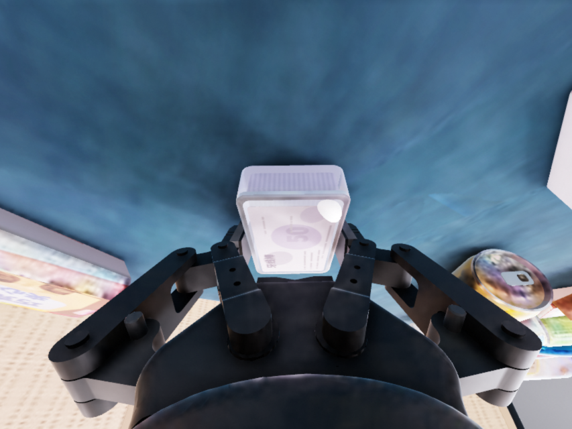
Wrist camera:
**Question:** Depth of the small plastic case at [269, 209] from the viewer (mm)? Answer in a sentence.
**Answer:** The small plastic case at [269, 209] is at a depth of 111 millimetres.

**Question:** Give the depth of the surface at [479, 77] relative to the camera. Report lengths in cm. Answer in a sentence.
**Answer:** Looking through the camera, the surface at [479, 77] is about 8.9 centimetres away.

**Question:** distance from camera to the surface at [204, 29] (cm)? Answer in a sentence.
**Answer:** Along the camera's viewing axis, the surface at [204, 29] is 7.8 centimetres out.

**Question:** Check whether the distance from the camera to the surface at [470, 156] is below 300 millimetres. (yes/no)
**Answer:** Yes.

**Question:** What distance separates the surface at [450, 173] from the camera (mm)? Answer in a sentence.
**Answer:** From the viewpoint of this photo, the surface at [450, 173] is 129 millimetres away.

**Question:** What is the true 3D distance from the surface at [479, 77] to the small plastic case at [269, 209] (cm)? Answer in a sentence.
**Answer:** Measured point to point, the surface at [479, 77] and the small plastic case at [269, 209] are 10.9 centimetres apart.

